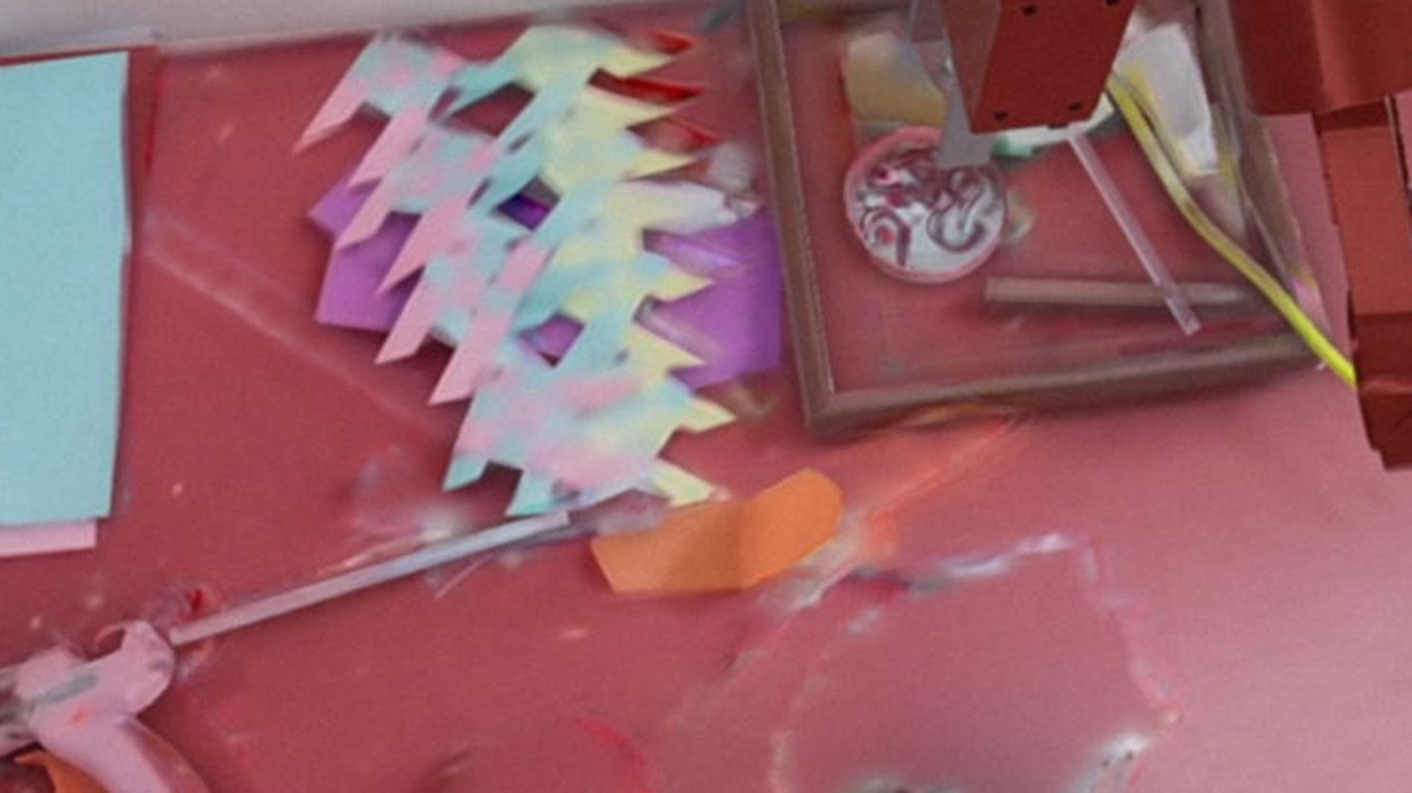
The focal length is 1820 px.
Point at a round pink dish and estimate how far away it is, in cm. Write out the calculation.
Pixel: (901, 204)
Edges: (850, 165), (993, 247)
Size in the image = √((993 - 850)² + (247 - 165)²) = 165 px
Physical size ≈ 7.5 cm
Distance = focal length · physical size / size in the image = 1820 · 7.5 / 165 = 82.7 cm
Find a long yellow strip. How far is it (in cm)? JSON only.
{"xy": [1152, 147], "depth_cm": 83.6}
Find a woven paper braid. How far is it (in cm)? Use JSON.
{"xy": [472, 250], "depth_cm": 79.6}
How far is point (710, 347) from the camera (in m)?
0.797
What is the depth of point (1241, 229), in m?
0.833
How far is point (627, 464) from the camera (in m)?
0.772
